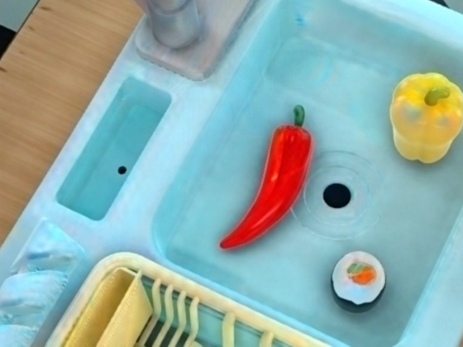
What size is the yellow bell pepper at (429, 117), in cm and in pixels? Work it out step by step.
True size ≈ 4.5 cm
Edges: (390, 109), (462, 124)
Size in pixels = sqrt((462 - 390)^2 + (124 - 109)^2) = 74 px
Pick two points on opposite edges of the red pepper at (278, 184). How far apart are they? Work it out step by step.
True size ≈ 2.5 cm
Edges: (263, 177), (298, 194)
Size in pixels = sqrt((298 - 263)^2 + (194 - 177)^2) = 39 px
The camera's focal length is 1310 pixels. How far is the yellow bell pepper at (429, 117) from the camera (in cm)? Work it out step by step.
Depth = focal length * true size / size in pixels = 1310 * 4.5 / 74 = 79.7 cm
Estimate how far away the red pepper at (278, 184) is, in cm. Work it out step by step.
Depth = focal length * true size / size in pixels = 1310 * 2.5 / 39 = 84.0 cm
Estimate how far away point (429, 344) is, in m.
0.736
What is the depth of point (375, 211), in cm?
83.4
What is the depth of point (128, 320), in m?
0.748
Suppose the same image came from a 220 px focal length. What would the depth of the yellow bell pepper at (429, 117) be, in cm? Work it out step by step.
Depth = focal length * true size / size in pixels = 220 * 4.5 / 74 = 13.4 cm
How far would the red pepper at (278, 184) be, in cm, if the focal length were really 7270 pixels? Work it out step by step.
Depth = focal length * true size / size in pixels = 7270 * 2.5 / 39 = 466.0 cm
